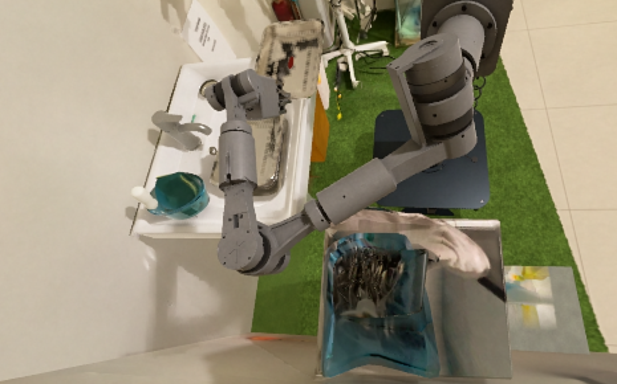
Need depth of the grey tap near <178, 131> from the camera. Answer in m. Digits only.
0.953
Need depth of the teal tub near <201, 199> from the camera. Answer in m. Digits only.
0.888
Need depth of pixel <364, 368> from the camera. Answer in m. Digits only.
0.657
